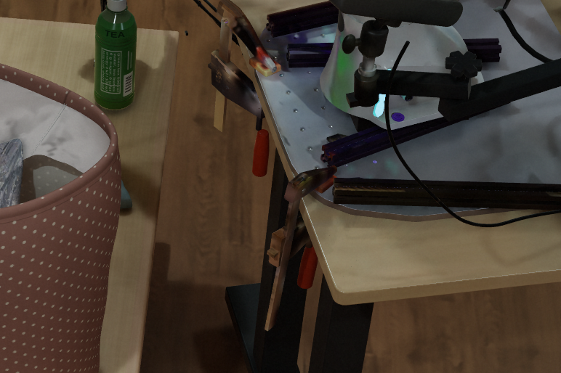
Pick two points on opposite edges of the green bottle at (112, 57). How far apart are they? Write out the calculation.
Physical size ≈ 6.5 cm
Endpoints: (94, 57), (135, 58)
Apparent size = √((135 - 94)² + (58 - 57)²) = 41 px
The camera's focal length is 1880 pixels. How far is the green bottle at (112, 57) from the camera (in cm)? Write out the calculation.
Distance = focal length · physical size / apparent size = 1880 · 6.5 / 41 = 298.0 cm
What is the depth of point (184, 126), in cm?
369.6
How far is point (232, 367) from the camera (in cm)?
323.1
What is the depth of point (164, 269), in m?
3.399
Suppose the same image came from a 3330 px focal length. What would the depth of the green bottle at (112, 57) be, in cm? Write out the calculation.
Distance = focal length · physical size / apparent size = 3330 · 6.5 / 41 = 527.9 cm
